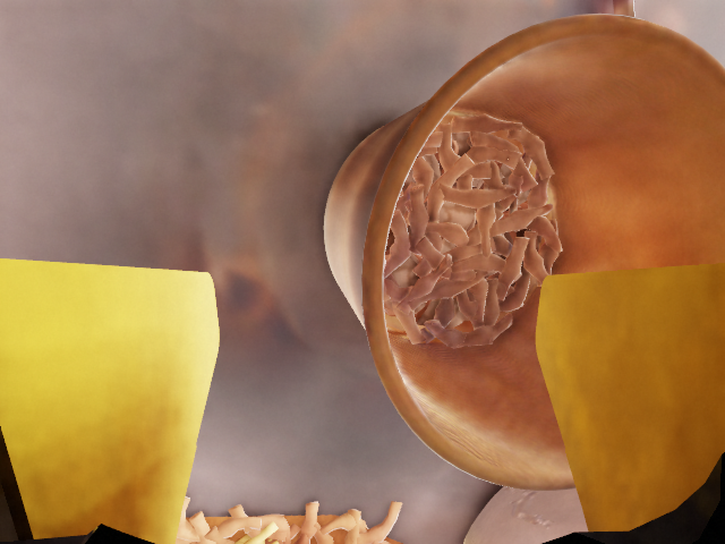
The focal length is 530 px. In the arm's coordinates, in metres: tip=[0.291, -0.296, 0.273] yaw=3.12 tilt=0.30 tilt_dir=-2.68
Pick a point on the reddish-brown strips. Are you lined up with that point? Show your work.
Reddish-brown strips: at (503, 258)
Where the gripper would land: (248, 200)
Gap right in the image ≈ 0.210 m
Gap up in the image ≈ -0.049 m
Image right, in the arm's axes = (cos(yaw), sin(yaw)) = (cos(3.12), sin(3.12)) = (-1.000, 0.022)
Image up, in the arm's axes = (-sin(yaw), cos(yaw)) = (-0.022, -1.000)
Move = gap right * image right + gap up * image up = 0.210 * (-1.000, 0.022) + (-0.049) * (-0.022, -1.000) = (-0.209, 0.054) m
Target = tip + move = (0.291, -0.296) + (-0.209, 0.054) = (0.082, -0.242) m
Length of the move = sqrt((-0.209)^2 + 0.054^2) = 0.216 m
Lined up (within 0.02 m)? 0.216 >= 0.02, so no
